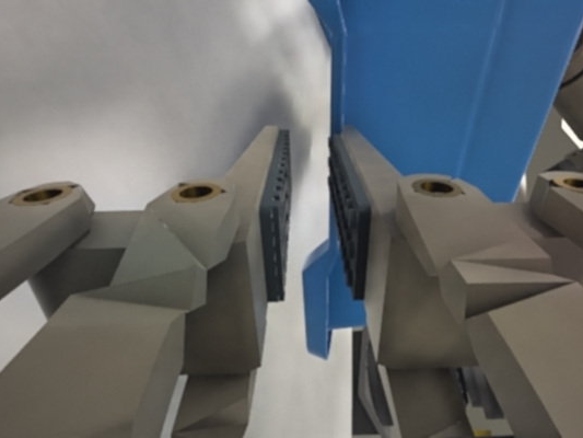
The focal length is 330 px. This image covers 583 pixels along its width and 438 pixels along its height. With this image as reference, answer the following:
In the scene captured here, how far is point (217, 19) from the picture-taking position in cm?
26.7

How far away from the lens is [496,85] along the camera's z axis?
9.5cm

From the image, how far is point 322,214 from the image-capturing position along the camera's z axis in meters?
0.381

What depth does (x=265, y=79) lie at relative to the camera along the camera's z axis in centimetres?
32.6

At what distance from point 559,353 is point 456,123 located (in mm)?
97

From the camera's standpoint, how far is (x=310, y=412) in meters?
0.247

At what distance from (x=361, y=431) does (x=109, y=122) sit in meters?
0.588

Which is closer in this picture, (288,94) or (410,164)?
(410,164)

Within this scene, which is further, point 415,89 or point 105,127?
point 105,127

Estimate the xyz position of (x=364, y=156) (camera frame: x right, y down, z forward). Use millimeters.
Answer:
(16, -13, 70)

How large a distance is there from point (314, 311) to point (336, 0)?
0.107m

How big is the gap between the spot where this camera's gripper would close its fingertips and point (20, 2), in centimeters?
12.7

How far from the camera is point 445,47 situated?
88 millimetres

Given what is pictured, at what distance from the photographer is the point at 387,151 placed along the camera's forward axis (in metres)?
0.106

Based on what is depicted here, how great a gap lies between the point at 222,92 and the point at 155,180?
0.109 meters

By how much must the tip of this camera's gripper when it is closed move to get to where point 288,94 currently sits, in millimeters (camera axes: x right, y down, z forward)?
(-9, -122, 275)

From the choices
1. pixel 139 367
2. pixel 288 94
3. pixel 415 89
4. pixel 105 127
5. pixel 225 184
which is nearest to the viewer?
pixel 139 367

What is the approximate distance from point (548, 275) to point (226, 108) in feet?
0.807

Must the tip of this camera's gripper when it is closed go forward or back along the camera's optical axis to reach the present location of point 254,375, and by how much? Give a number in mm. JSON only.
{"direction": "back", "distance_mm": 48}

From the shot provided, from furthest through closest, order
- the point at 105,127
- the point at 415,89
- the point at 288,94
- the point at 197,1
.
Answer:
the point at 288,94
the point at 197,1
the point at 105,127
the point at 415,89

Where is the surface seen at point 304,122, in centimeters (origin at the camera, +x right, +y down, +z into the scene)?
(1.7, -11.8, 40.6)

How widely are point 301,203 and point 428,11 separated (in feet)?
0.830

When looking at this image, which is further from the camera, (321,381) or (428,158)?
(321,381)

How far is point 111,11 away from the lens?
0.557ft

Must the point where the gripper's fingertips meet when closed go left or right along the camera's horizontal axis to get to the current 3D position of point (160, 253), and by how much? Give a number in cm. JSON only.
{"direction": "left", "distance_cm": 1.7}

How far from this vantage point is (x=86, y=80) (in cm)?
14.8

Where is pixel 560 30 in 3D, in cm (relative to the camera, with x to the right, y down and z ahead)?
(7.3, -5.1, 8.6)
